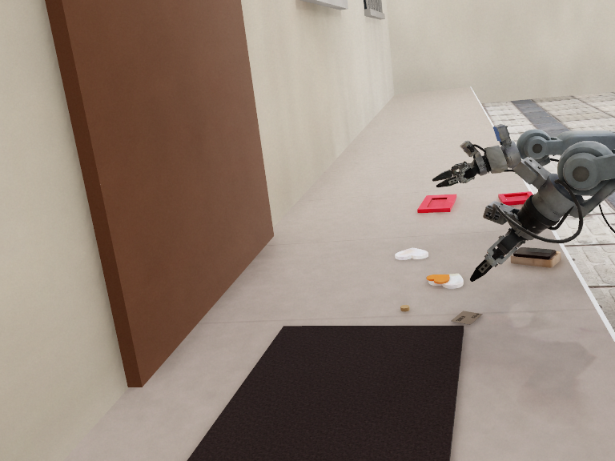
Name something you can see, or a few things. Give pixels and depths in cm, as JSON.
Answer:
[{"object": "white heart", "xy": [420, 253], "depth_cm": 178.2}, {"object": "red mould", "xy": [432, 201], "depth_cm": 234.5}, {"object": "beige box", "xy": [524, 262], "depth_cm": 161.7}]

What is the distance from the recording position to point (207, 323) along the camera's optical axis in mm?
1505

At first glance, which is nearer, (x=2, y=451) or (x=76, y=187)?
(x=2, y=451)

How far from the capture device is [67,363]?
1063 mm

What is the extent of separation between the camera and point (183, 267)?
1.46 m

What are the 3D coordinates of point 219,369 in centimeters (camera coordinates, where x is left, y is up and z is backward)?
(17.0, -26.9, -127.2)

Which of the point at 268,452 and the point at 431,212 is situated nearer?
the point at 268,452

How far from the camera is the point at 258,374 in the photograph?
1.21 m

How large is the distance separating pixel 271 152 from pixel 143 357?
3.958 feet

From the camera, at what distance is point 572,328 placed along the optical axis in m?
1.26

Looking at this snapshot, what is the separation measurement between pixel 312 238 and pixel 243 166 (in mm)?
346

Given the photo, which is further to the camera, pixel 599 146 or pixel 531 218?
pixel 531 218

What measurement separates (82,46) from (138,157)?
0.806 ft

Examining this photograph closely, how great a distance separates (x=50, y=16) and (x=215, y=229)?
70.6 cm

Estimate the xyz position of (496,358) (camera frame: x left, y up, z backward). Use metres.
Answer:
(-0.340, -0.230, -1.179)

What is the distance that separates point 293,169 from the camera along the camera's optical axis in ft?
8.59

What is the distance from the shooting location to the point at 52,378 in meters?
1.02

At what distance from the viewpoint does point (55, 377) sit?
1030mm
